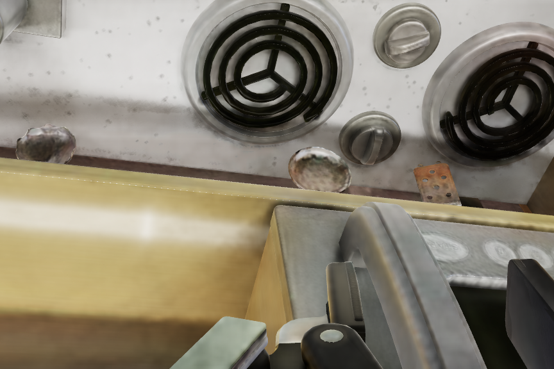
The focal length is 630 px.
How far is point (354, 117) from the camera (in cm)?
52.8
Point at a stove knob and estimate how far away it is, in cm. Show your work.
Location: (402, 45)
Edge pixels: (389, 57), (423, 24)
Size in the image = sqrt((423 - 389)^2 + (57 - 24)^2) = 47 px
Real size ≈ 3.5 cm
Distance = focal length * real size / size in the image = 630 * 3.5 / 47 = 46.9 cm
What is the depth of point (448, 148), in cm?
54.4
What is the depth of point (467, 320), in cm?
23.7
